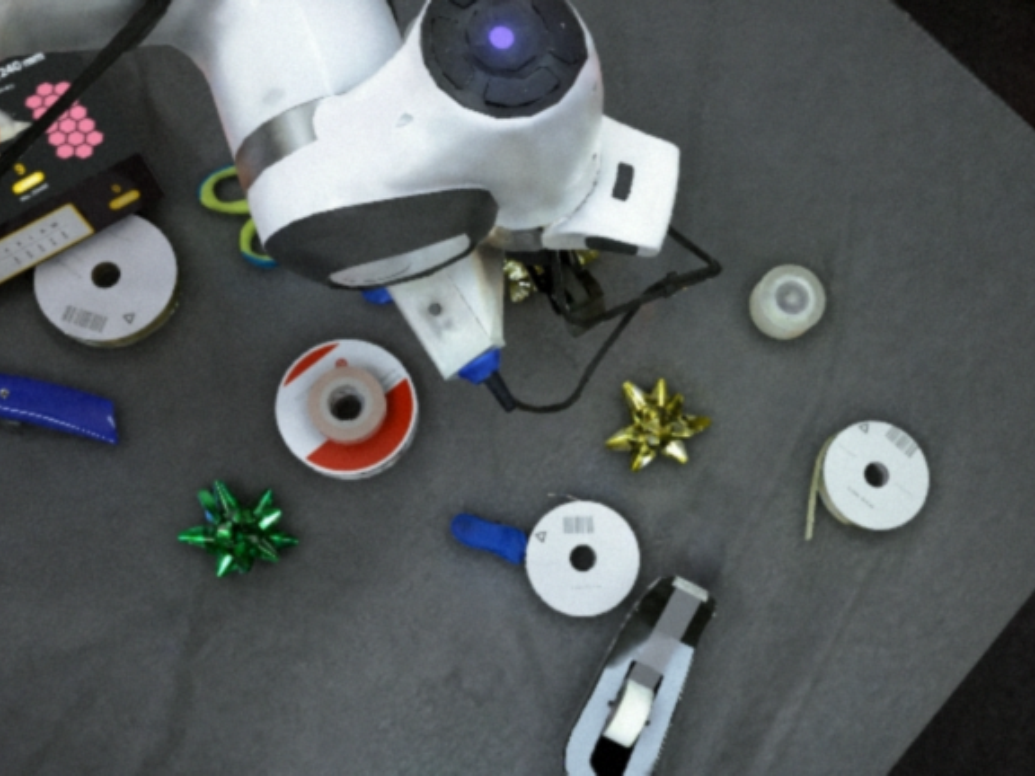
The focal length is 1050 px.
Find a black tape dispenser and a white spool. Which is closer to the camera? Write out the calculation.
Black tape dispenser: pixel (645, 643), depth ≈ 71.5 cm
White spool: pixel (895, 475), depth ≈ 79.5 cm
Compare the depths: 71.5 < 79.5
Answer: black tape dispenser
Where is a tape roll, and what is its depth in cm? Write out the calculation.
Position in the image: (374, 390)
Opposite edges: (307, 405), (385, 405)
Apparent size = 385 - 307 = 78 px
True size ≈ 5.4 cm
Distance from the camera = focal length * true size / apparent size = 1050 * 5.4 / 78 = 72.7 cm
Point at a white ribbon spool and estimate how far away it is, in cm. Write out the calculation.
Position in the image: (554, 581)
Opposite edges: (532, 534), (634, 585)
Apparent size = sqrt((634 - 532)^2 + (585 - 534)^2) = 114 px
True size ≈ 8.2 cm
Distance from the camera = focal length * true size / apparent size = 1050 * 8.2 / 114 = 75.5 cm
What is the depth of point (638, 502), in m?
0.791
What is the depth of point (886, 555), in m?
0.804
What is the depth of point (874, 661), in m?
0.787
